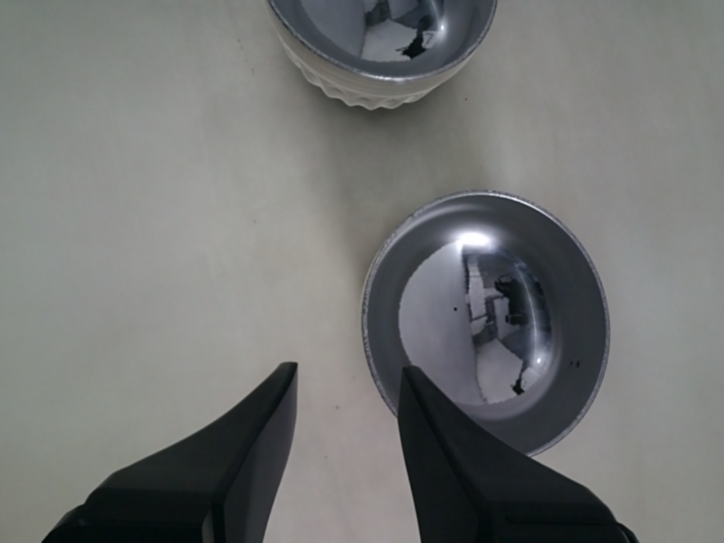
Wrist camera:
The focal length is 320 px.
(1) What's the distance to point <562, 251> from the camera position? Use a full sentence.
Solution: Measured from the camera, point <562, 251> is 187 millimeters away.
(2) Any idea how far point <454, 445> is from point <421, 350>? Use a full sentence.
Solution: The distance of point <454, 445> from point <421, 350> is about 145 millimeters.
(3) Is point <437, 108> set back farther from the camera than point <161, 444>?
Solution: Yes
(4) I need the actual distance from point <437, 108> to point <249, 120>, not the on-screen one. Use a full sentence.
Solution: The distance of point <437, 108> from point <249, 120> is about 141 millimeters.
